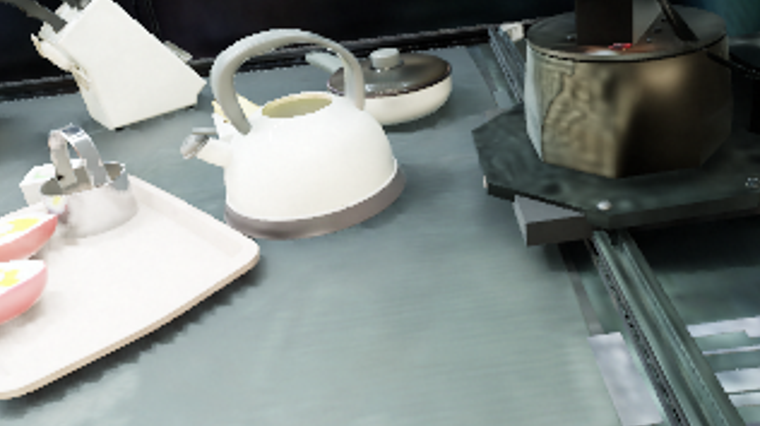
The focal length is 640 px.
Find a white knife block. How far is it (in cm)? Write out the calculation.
Position in the image: (111, 99)
Edge pixels: (86, 104), (148, 32)
Span in the image = √((148 - 86)² + (104 - 32)²) = 95 px
Physical span ≈ 10.2 cm
Distance = focal length × physical span / span in the image = 640 × 10.2 / 95 = 68.7 cm
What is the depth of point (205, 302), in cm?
36.8
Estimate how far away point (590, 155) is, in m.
0.39
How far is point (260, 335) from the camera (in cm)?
33.6
